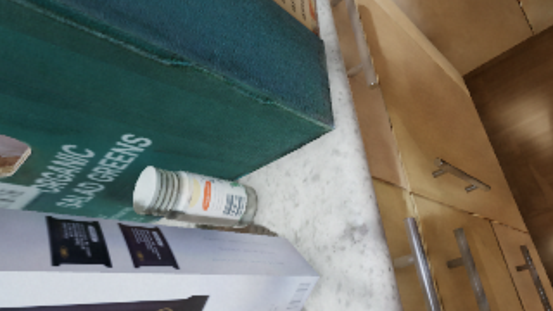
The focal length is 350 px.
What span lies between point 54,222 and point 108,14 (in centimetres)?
11.2

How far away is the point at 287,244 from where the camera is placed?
30.6 cm

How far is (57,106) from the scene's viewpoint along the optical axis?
10.44 inches

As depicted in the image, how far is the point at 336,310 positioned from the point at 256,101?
167 millimetres

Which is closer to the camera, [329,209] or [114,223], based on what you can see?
[114,223]

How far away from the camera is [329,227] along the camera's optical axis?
0.927ft

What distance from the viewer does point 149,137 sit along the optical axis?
0.307 meters

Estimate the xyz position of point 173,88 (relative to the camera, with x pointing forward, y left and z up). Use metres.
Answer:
(0.251, 0.062, 0.043)

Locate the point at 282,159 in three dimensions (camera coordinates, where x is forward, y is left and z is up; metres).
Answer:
(0.352, -0.013, -0.005)

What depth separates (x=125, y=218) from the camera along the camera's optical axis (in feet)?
1.655

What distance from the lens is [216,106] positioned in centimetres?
27.1

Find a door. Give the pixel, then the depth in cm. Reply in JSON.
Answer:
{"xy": [422, 99], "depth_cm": 59.4}

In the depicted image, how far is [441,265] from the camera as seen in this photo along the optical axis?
37.1 centimetres

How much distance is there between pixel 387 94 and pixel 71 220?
1.324ft

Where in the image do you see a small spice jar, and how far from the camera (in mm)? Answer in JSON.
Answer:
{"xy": [177, 199], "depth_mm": 315}

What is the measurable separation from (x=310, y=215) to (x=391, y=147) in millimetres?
173

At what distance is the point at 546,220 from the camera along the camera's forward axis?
0.813 meters

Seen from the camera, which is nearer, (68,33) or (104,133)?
(68,33)

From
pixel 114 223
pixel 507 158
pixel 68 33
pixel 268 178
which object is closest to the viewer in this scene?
pixel 68 33
